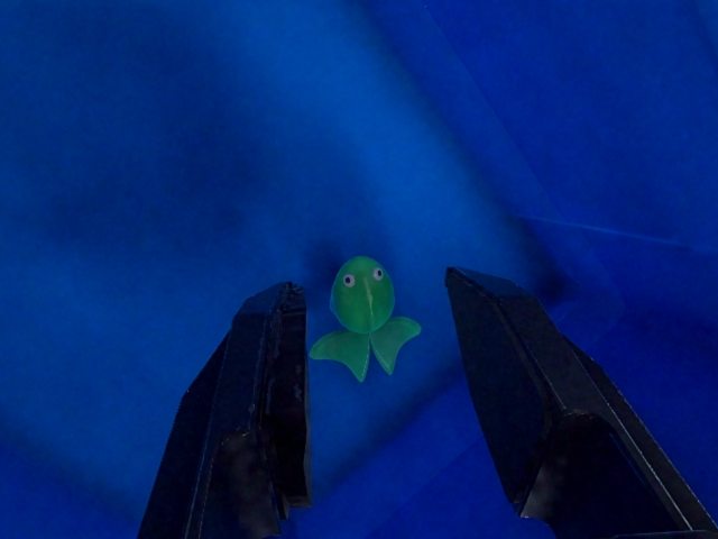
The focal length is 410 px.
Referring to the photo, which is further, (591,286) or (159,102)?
(591,286)

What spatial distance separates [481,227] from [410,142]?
0.04 meters

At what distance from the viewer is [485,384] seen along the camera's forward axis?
8.2 centimetres

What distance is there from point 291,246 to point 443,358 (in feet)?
0.23

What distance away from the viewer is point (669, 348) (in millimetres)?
115

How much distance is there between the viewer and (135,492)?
13.8cm

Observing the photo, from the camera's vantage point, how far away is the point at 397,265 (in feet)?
0.46

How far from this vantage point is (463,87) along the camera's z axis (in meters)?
0.10

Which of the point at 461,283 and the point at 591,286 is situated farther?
the point at 591,286

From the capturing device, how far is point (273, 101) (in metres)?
0.12

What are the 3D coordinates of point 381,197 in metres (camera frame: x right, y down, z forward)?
(0.007, -0.023, 0.132)

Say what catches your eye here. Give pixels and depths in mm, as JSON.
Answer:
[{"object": "green toy fish", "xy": [359, 276], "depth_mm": 102}]

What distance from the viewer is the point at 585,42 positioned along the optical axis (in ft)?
0.22

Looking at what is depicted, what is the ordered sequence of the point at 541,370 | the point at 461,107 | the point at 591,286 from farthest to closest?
the point at 591,286 > the point at 461,107 > the point at 541,370

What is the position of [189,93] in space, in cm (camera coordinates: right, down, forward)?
(-4.7, -4.9, 11.1)

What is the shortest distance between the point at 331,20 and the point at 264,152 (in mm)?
41

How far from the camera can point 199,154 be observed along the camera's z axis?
0.12 metres

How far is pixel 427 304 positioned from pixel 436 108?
0.07m
